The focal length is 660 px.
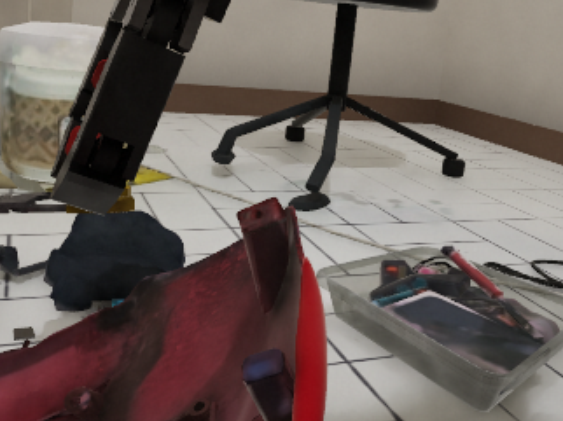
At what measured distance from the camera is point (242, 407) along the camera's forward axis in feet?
0.980

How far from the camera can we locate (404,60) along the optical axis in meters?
2.254

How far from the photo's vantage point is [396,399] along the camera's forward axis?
585mm

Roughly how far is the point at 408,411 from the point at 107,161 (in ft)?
1.074

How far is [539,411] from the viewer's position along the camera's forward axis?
1.917 feet

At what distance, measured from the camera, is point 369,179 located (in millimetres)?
1403

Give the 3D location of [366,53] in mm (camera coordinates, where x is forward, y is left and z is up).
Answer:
(2194, -290, 538)

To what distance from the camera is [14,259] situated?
75.5 cm

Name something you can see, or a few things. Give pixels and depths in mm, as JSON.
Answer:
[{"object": "clear parts box", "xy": [410, 343], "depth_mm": 602}]

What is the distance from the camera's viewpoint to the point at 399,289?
726 millimetres

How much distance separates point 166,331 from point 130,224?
404mm

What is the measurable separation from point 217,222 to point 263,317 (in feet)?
2.280

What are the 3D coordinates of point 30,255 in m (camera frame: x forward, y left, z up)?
(0.827, 0.302, -0.052)

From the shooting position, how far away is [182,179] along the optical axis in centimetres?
122.5
